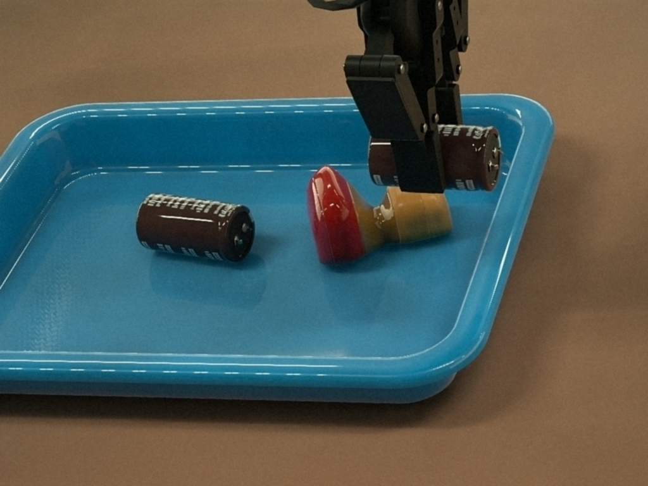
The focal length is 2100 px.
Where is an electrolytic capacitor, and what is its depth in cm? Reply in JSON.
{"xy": [471, 149], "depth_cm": 102.9}
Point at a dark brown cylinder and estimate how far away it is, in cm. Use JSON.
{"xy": [216, 227], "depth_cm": 116.2}
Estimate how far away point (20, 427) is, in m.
1.09
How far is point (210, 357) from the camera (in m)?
1.05
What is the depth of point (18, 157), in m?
1.26
